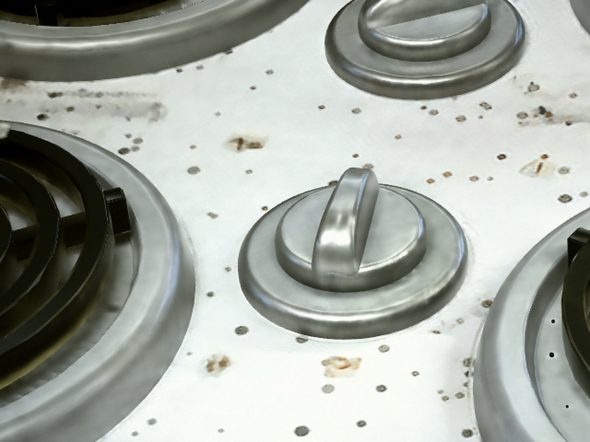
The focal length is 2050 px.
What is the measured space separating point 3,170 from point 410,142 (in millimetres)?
103

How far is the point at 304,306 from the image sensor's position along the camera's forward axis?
46.1 cm

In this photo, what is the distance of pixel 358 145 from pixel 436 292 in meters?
0.068

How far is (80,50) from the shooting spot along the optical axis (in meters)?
0.550

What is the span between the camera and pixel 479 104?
0.528m

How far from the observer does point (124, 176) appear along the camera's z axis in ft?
1.630

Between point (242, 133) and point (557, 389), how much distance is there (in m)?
0.131

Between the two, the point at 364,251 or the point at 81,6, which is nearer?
the point at 364,251

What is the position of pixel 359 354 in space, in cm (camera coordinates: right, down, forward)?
(1.4, 3.0, 45.5)

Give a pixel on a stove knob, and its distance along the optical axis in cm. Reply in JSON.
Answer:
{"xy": [329, 252], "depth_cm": 45.9}

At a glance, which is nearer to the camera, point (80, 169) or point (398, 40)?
point (80, 169)

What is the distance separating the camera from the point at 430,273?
0.466m

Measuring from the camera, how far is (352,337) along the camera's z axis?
459mm

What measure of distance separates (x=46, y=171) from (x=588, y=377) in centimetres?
14.9

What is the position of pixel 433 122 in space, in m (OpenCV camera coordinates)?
(0.035, -0.025, 0.524)

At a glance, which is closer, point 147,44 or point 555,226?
point 555,226

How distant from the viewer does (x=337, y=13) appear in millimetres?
559

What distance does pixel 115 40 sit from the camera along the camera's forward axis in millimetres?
550
